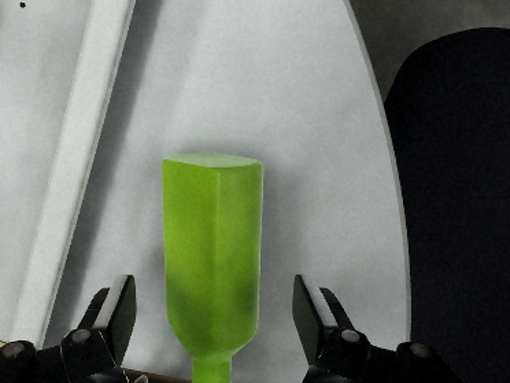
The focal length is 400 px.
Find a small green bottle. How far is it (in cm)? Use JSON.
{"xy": [200, 194], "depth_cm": 15.5}
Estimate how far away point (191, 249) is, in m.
0.165
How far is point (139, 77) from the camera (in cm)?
18.1
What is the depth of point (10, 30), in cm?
17.1
